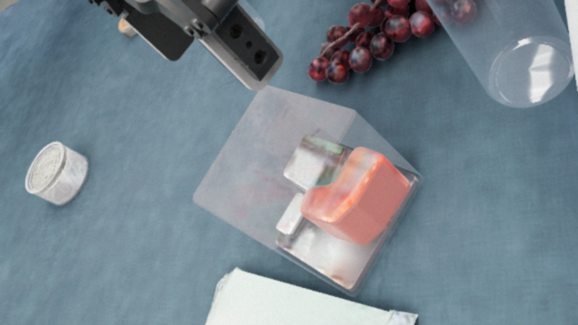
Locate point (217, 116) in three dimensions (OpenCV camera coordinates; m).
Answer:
(-0.067, -0.042, 0.537)

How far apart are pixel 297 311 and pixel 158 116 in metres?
0.30

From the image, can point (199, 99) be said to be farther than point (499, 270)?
Yes

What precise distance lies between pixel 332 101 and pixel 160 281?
0.20m

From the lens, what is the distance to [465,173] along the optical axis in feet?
1.19

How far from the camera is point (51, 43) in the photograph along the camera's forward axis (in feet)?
2.79

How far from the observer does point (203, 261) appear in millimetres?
461

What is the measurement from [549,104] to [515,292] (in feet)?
0.39

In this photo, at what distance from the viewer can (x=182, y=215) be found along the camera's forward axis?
502 mm

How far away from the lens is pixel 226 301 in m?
0.40

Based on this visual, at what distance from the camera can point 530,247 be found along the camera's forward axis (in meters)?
0.32

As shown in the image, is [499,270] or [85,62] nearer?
[499,270]

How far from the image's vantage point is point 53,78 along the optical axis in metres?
0.79

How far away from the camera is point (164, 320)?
45.7 centimetres

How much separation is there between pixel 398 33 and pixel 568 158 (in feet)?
0.50

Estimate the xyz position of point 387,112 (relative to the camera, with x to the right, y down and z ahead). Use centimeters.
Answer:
(7.2, -3.7, 42.1)

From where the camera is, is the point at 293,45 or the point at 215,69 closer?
the point at 293,45
